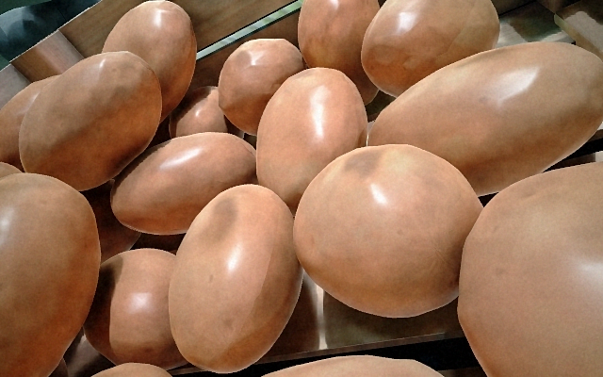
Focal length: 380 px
<question>Tell me the distance from the viewpoint to the brown potato at (x=380, y=253). (Unit: cm) Number only.</question>
<answer>8.5</answer>
<question>Pixel (x=85, y=162) is how far from the brown potato at (x=380, y=253)? (Unit: cm) Number only.</question>
<answer>16.8</answer>
<question>How far back from the lens is pixel (x=345, y=270)? (Unit: cm) Number only.</question>
<answer>9.2</answer>
<question>Work out which of pixel (x=239, y=373) and pixel (x=80, y=229) is closer to the camera.</question>
<answer>pixel (x=80, y=229)</answer>
<question>Please determine how far apart pixel (x=239, y=373) and pixel (x=11, y=348) are. (Unit: cm) Number only.</question>
<answer>10.4</answer>
<question>What depth would a depth sensor at the camera report for pixel (x=443, y=341)? (Unit: cm) Number only.</question>
<answer>15.6</answer>
<question>distance pixel (x=80, y=229) and pixel (x=443, y=341)
(Unit: cm) Number only.</question>
<answer>15.1</answer>
<question>Do you think pixel (x=11, y=348) or pixel (x=85, y=162) is closer to the camera?</question>
<answer>pixel (x=11, y=348)</answer>
